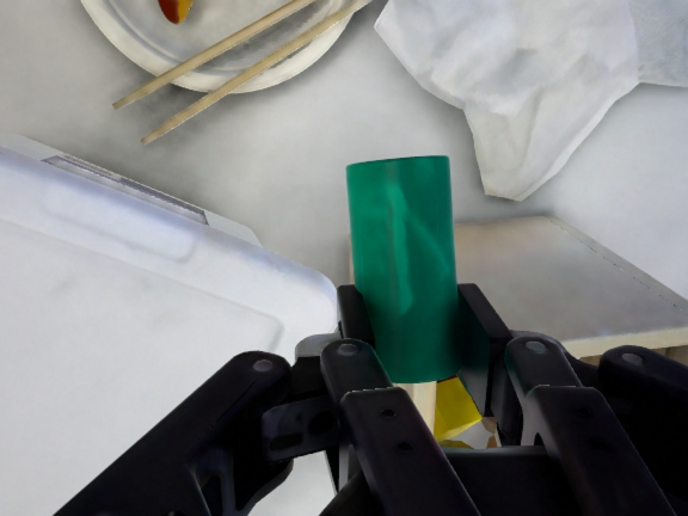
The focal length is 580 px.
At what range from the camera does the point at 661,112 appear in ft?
1.233

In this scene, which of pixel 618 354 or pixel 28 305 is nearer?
pixel 618 354

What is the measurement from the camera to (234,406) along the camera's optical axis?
10.6 centimetres

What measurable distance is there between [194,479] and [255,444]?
0.107ft

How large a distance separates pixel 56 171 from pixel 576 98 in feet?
0.895

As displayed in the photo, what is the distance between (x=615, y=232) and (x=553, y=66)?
0.474 feet

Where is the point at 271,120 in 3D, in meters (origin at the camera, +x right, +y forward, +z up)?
(-0.042, 0.331, 0.080)

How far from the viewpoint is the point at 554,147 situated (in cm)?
36.3

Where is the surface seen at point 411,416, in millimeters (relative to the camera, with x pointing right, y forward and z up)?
(11, 97, -26)

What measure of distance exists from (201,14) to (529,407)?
0.883ft

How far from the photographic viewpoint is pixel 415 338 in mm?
154

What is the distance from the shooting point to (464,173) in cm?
36.7

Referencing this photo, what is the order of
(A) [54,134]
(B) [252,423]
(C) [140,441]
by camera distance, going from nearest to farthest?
(C) [140,441] < (B) [252,423] < (A) [54,134]

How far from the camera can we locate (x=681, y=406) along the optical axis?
0.113 m

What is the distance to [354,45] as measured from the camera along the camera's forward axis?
323 mm

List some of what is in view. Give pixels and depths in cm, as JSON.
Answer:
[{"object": "green cylinder", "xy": [419, 229], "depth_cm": 15.2}, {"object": "wooden chopstick", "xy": [277, 13], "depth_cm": 28.8}]

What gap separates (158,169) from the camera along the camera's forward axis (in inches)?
12.99

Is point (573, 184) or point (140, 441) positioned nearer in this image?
point (140, 441)
